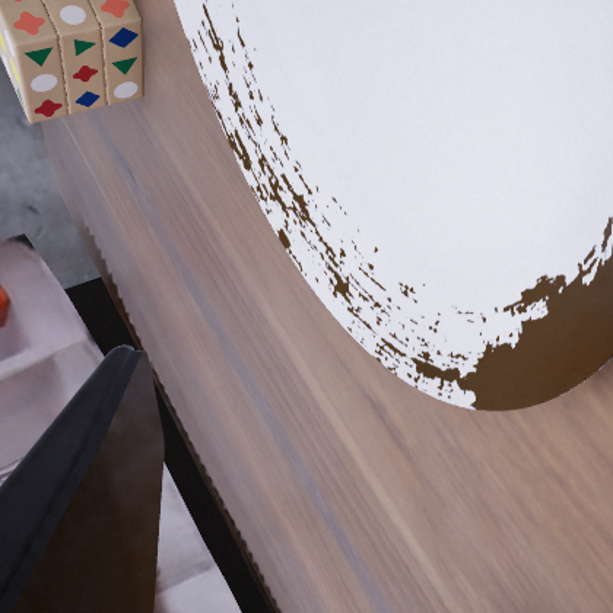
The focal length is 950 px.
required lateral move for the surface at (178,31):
Left
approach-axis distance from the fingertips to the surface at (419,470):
16.9 cm
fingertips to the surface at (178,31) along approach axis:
32.0 cm
